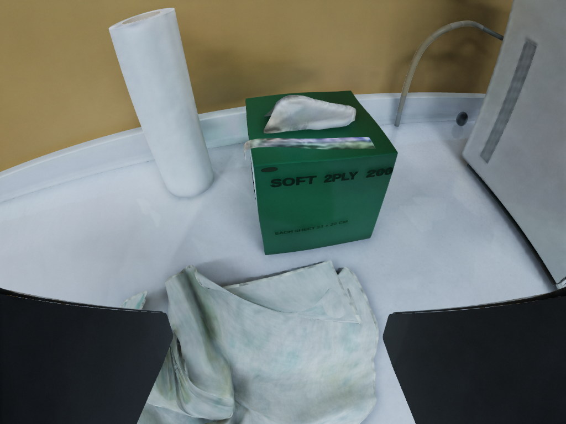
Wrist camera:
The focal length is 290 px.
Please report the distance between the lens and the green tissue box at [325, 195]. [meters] Depth: 0.244m.
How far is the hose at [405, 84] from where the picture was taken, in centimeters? Approximately 37.8cm.
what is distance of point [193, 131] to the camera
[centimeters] Depth: 29.5cm.
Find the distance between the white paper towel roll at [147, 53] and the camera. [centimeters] It's 21.0cm away.
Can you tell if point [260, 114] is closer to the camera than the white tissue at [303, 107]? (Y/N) N
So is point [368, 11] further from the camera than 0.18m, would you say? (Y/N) Y
